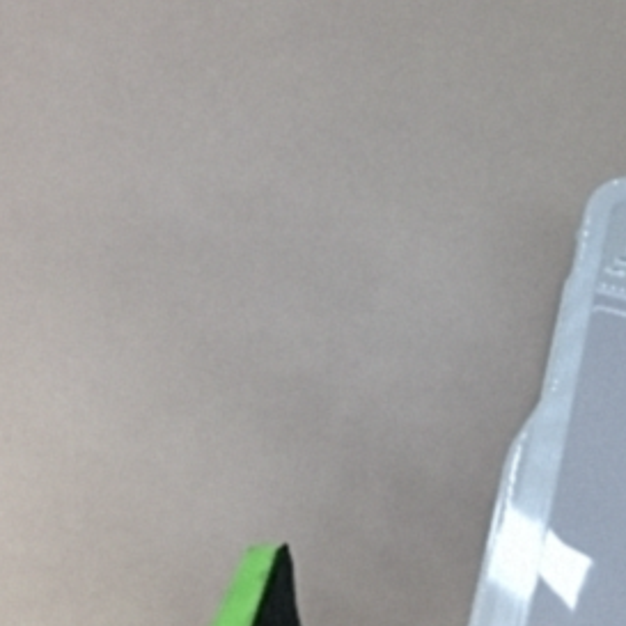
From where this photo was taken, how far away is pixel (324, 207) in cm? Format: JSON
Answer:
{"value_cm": 27.1}
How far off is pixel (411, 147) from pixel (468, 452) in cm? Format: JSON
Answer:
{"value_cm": 10.1}
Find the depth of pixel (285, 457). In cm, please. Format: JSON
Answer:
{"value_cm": 26.1}
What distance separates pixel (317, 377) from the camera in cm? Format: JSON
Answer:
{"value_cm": 26.3}
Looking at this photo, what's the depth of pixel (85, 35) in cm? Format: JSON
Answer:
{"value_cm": 28.6}
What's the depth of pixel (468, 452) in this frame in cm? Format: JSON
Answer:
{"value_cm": 25.5}
